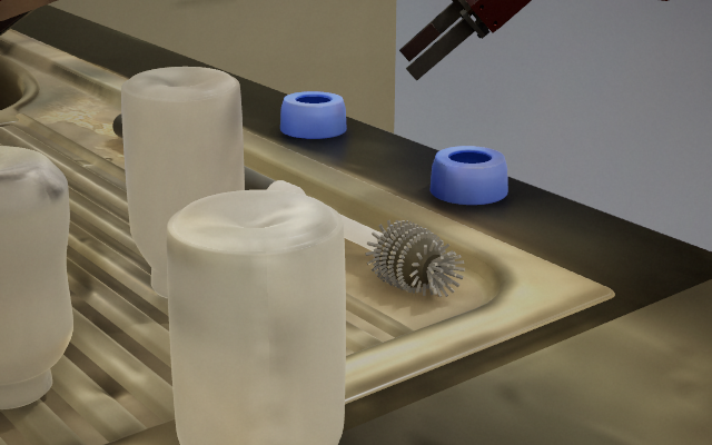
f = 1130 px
the frosted bottle at (x=270, y=295) depth estimate = 315 millimetres
which farther the blue ring collar at (x=486, y=170) vs pixel (x=208, y=190) = the blue ring collar at (x=486, y=170)
pixel (x=373, y=272) range from camera = 562 millimetres
distance from camera to pixel (x=79, y=104) = 836 millimetres
the bottle brush at (x=409, y=253) vs pixel (x=460, y=408) depth delta = 101 millimetres
more distant: pixel (x=147, y=283) or pixel (x=189, y=330) = pixel (x=147, y=283)
estimated 3D distance, the bottle brush at (x=409, y=253) to the blue ring collar at (x=486, y=170) = 115 millimetres
the frosted bottle at (x=270, y=295) to pixel (x=373, y=272) dist = 249 millimetres
